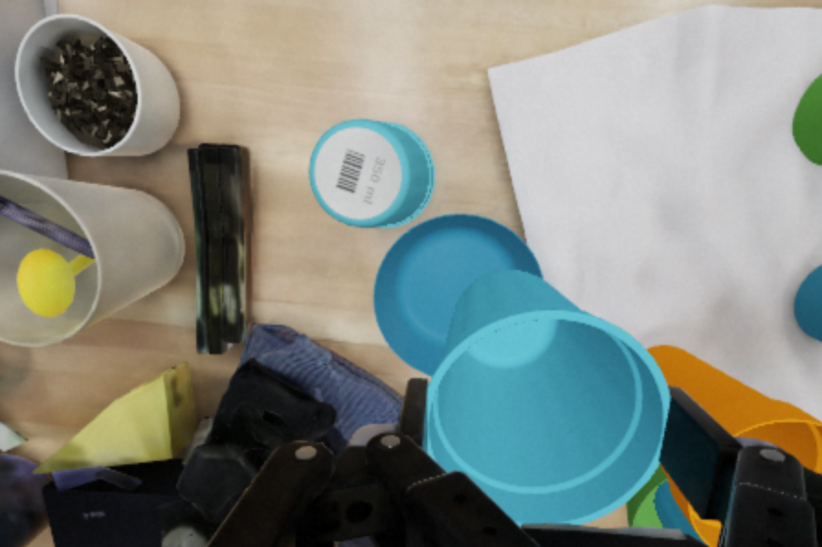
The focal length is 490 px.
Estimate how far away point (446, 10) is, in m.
0.331
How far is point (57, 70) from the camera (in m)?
0.313
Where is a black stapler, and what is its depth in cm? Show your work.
Pixel: (221, 290)
Opposite edges: (219, 143), (229, 350)
Apparent size = sqrt((229 - 219)**2 + (350 - 143)**2) = 207 px
Physical size ~ 15.8 cm
Distance = focal length * physical size / apparent size = 490 * 15.8 / 207 = 37.4 cm
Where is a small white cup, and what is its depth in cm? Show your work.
Pixel: (87, 65)
Opposite edges: (64, 150), (124, 36)
Apparent size = sqrt((124 - 64)**2 + (150 - 36)**2) = 129 px
Physical size ~ 8.2 cm
Distance = focal length * physical size / apparent size = 490 * 8.2 / 129 = 31.1 cm
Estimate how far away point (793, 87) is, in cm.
32.6
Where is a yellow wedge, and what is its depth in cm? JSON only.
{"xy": [162, 434], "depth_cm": 39.0}
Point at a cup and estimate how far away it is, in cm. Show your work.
Pixel: (26, 289)
Opposite edges: (68, 179), (68, 337)
Apparent size = 337 - 179 = 158 px
Physical size ~ 9.3 cm
Distance = focal length * physical size / apparent size = 490 * 9.3 / 158 = 28.8 cm
